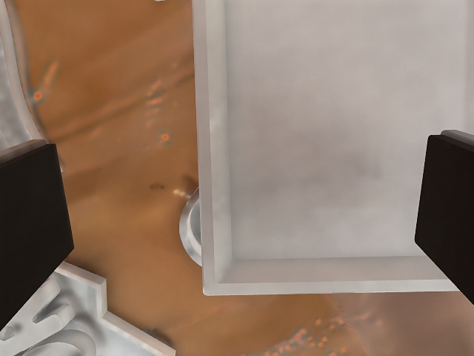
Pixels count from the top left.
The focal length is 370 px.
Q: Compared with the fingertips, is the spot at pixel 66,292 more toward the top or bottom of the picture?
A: bottom
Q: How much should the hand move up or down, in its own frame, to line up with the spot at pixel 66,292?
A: down: 4 in
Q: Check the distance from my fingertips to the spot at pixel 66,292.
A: 6 in
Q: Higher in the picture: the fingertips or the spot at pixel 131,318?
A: the fingertips
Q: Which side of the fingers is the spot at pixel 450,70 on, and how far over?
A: right: 3 in
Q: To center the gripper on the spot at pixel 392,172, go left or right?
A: right
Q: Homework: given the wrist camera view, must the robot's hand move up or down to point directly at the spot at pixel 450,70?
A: up
